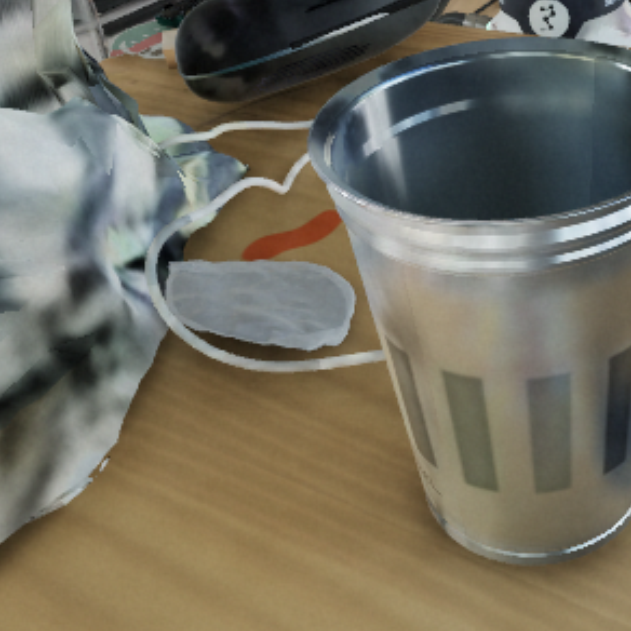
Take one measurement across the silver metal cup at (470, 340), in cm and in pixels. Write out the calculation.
True span ~ 13.4 cm
Opposite edges: (438, 520), (525, 37)
Apparent span = sqrt((525 - 438)**2 + (520 - 37)**2) = 491 px
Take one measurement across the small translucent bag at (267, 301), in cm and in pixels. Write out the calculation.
True span ~ 7.2 cm
Opposite edges: (166, 291), (353, 310)
Apparent span = sqrt((353 - 166)**2 + (310 - 291)**2) = 188 px
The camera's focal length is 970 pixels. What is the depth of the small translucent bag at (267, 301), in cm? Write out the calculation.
Distance from the camera = focal length * true span / apparent span = 970 * 7.2 / 188 = 37.1 cm
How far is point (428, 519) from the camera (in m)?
0.28
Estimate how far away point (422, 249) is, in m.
0.20
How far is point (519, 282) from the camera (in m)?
0.20
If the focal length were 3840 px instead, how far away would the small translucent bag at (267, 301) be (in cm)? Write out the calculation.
Distance from the camera = focal length * true span / apparent span = 3840 * 7.2 / 188 = 147.1 cm
